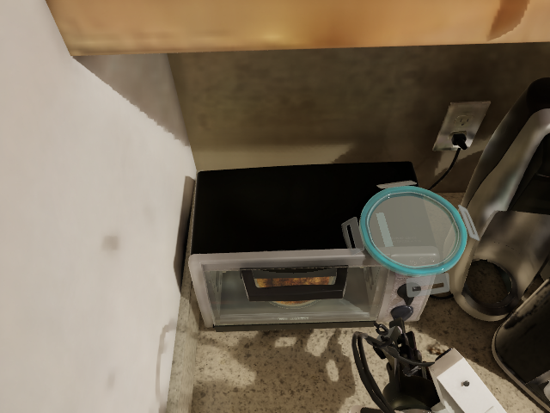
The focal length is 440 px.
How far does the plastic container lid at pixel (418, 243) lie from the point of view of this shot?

Approx. 682 mm

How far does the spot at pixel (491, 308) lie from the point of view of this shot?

Approx. 819 mm

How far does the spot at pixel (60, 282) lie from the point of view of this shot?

Approx. 356 mm

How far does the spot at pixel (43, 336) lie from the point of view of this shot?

Approx. 329 mm

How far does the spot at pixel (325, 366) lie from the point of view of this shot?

Approx. 791 mm

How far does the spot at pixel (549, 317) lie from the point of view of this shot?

Approx. 632 mm

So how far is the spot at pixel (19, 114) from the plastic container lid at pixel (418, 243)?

Approx. 562 mm

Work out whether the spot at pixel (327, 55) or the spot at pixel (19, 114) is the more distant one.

The spot at pixel (327, 55)

